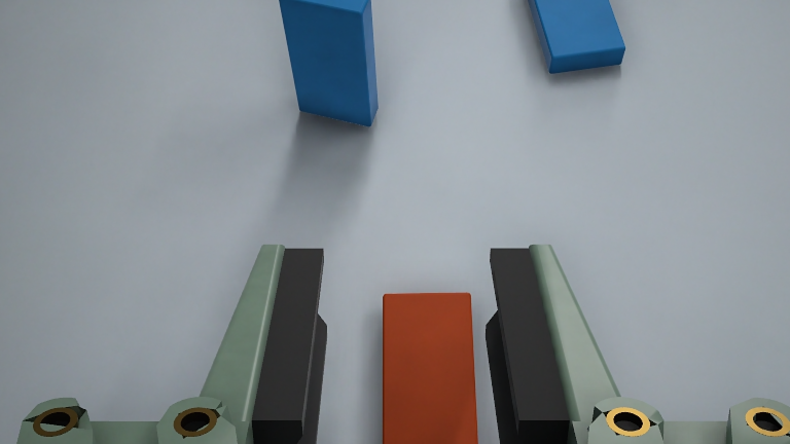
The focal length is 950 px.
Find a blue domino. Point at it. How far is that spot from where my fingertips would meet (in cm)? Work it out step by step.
Where the fingertips would meet: at (406, 294), depth ~ 18.9 cm
Blue domino: at (329, 49), depth ~ 22.9 cm
Ahead = object depth - fingertip depth = 22.9 - 18.9 = 4.0 cm
Right of the fingertips ~ -1.8 cm
Down from the fingertips ~ -5.6 cm
Total distance = sqrt(ahead**2 + right**2 + down**2) = sqrt(4.0**2 + (-1.8)**2 + (-5.6)**2) = 7.1 cm
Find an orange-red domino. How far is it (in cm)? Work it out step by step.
Location: (437, 395)
Opposite edges: (382, 367), (474, 367)
Apparent size = 474 - 382 = 92 px
Actual size ~ 2.0 cm
Distance from the camera = focal length * actual size / apparent size = 950 * 2.0 / 92 = 20.7 cm
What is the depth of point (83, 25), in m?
0.275
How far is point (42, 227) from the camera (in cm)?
24.1
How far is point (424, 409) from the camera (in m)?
0.206
